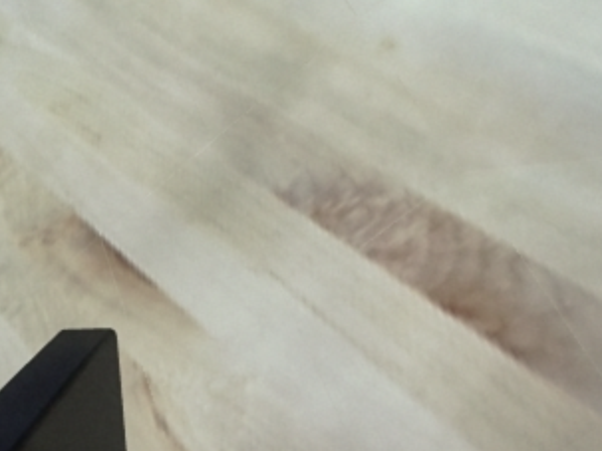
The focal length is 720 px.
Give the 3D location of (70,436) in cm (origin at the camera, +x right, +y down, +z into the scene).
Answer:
(-2.6, 2.4, 9.1)

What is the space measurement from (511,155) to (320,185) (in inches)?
4.31

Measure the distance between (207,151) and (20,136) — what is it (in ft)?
0.602

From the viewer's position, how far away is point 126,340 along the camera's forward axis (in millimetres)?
455

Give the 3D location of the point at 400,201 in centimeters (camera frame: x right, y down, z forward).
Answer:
(5.3, -1.3, 37.4)

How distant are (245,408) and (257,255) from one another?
8.1 centimetres

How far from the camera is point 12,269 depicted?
527 millimetres

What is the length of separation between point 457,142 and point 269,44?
0.149 meters

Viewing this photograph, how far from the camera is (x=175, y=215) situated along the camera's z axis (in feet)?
1.498

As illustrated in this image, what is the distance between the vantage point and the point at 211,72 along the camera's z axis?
0.468 meters

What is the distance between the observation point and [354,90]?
0.404 meters

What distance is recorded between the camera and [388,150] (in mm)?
384

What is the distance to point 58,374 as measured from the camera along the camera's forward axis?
9.2cm

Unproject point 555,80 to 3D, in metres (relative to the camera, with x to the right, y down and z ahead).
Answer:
(0.126, -0.072, 0.340)

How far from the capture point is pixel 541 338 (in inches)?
12.64

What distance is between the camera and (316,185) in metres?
0.404
